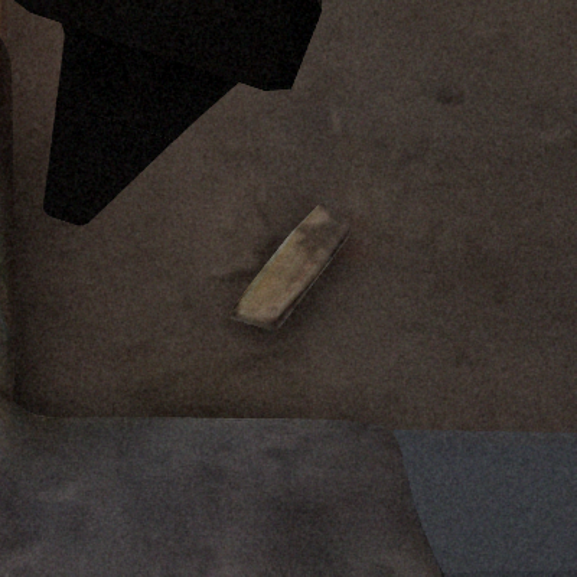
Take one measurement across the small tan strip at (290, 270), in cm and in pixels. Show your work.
Real size ≈ 1.4 cm
Edges: (272, 256), (311, 286)
Apparent size = √((311 − 272)² + (286 − 256)²) = 49 px
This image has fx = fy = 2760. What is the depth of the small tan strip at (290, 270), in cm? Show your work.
Distance from the camera = focal length × real size ÷ apparent size = 2760 × 1.4 ÷ 49 = 78.9 cm
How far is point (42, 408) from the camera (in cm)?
71.5
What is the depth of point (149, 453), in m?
0.679
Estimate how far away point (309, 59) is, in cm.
84.2
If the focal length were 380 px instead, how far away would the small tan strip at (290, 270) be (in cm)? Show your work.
Distance from the camera = focal length × real size ÷ apparent size = 380 × 1.4 ÷ 49 = 10.9 cm
